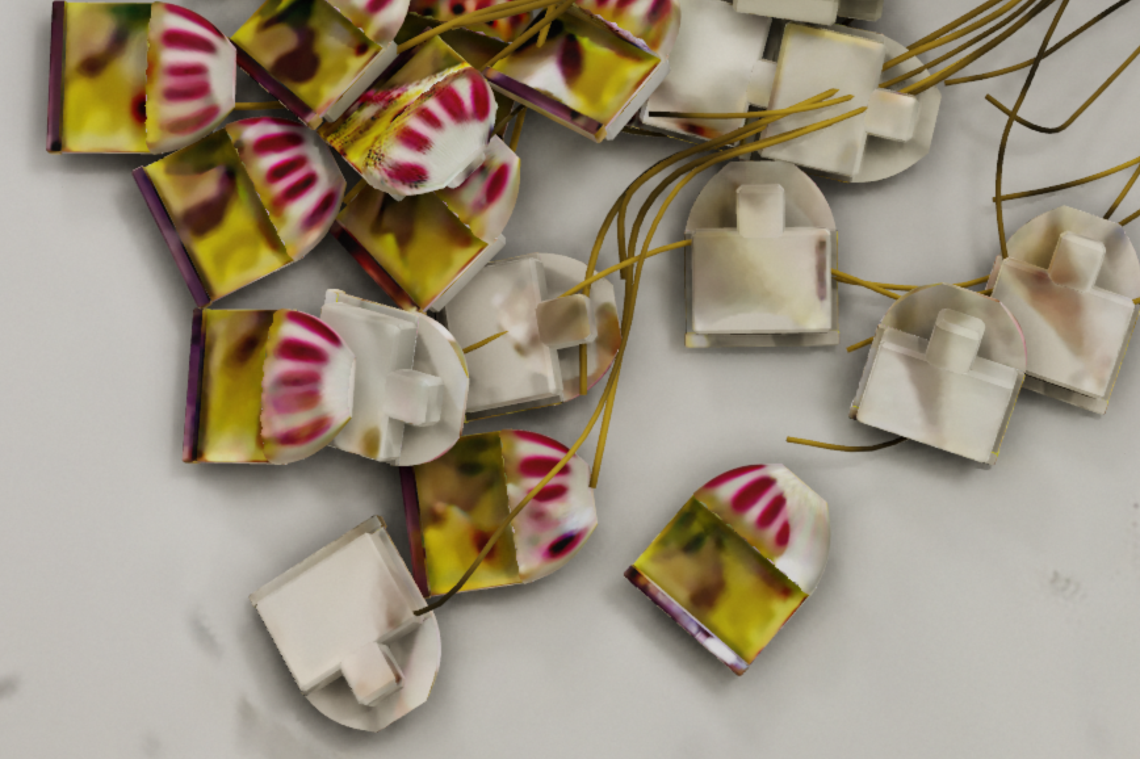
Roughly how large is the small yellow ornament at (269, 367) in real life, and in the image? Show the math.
Actual span ~ 3.5 cm
Edge pixels: (268, 463), (270, 310)
Span in pixels = sqrt((270 - 268)**2 + (463 - 310)**2) = 153 px
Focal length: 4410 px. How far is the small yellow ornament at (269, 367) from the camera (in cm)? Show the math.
Distance = focal length * actual span / span in pixels = 4410 * 3.5 / 153 = 100.9 cm
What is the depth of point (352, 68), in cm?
99.2
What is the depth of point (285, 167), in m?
0.994
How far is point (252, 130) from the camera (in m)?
0.997
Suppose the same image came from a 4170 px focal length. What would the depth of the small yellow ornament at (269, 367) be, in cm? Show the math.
Distance = focal length * actual span / span in pixels = 4170 * 3.5 / 153 = 95.4 cm
